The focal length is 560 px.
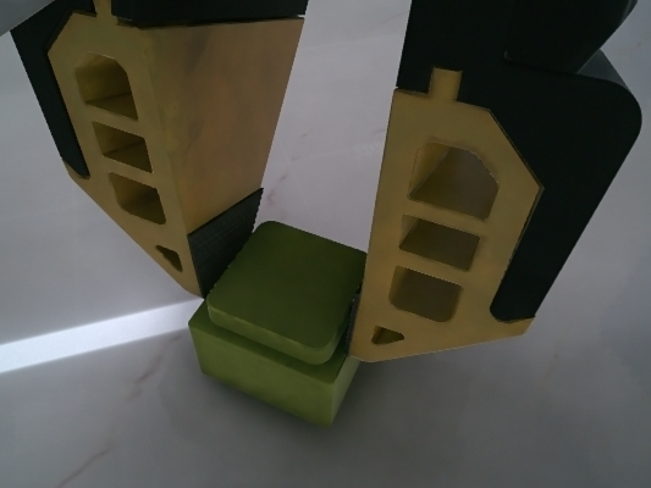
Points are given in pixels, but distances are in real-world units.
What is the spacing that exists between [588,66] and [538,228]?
0.76 inches

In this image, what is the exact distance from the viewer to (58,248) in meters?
0.149

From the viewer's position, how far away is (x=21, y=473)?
0.109 meters

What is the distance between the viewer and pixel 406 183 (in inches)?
2.90

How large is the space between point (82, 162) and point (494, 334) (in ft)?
0.249

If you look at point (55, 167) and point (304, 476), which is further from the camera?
point (55, 167)

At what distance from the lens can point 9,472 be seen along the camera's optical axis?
109mm

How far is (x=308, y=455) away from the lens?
0.114m

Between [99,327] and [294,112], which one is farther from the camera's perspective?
[294,112]

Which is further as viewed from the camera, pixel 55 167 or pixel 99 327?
pixel 55 167

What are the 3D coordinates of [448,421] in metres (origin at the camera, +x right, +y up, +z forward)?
(0.026, -0.038, 0.120)

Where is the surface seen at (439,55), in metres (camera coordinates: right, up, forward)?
(0.012, 0.020, 0.060)

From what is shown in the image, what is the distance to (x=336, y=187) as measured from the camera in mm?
168

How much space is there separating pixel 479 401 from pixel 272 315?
5.1cm

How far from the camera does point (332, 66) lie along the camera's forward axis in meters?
0.213

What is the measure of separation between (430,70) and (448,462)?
83mm

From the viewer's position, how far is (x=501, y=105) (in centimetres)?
6.1
